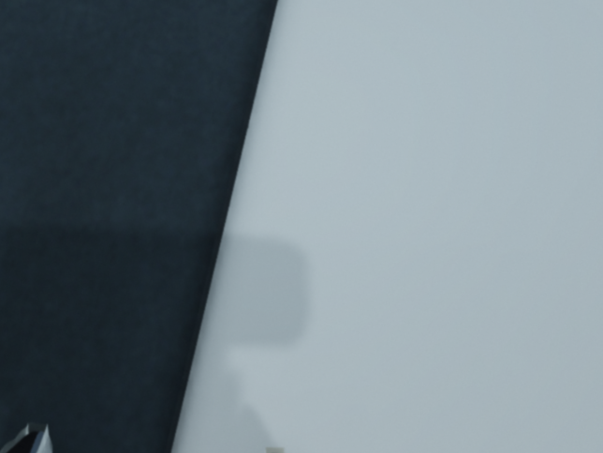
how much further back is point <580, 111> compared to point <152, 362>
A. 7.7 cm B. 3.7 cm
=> B.
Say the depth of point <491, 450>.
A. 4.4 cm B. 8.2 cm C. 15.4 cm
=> C.
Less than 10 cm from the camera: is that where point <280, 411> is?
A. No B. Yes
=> A.
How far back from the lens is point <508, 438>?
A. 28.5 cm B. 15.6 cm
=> B.
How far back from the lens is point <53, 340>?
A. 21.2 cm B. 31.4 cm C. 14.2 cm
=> C.
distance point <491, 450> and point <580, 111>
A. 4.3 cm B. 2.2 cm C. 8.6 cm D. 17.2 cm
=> C.
